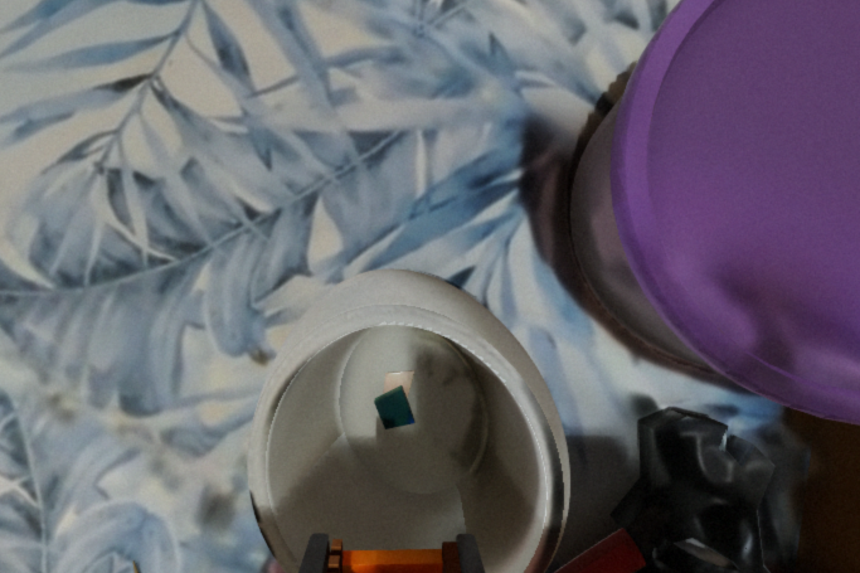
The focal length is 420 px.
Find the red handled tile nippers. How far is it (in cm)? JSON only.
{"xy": [678, 459], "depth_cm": 17.2}
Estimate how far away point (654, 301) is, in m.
0.127
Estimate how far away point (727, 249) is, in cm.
12.5
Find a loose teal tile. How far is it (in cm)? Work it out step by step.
Position in the image: (397, 414)
Edge pixels: (387, 391), (400, 425)
Span in the image = sqrt((400 - 387)^2 + (425 - 391)^2) = 36 px
Physical span: about 1.6 cm
Depth = focal length * physical span / span in the image = 420 * 1.6 / 36 = 18.7 cm
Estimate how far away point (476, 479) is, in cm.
17.1
